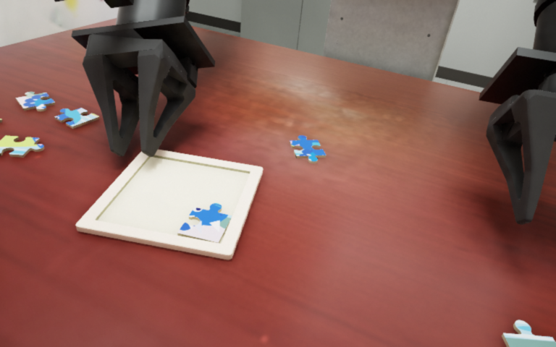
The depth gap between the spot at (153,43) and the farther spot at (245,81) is 20.7 centimetres.
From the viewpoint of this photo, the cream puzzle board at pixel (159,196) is 30.1 centimetres away.
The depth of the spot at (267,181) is 33.7 centimetres.
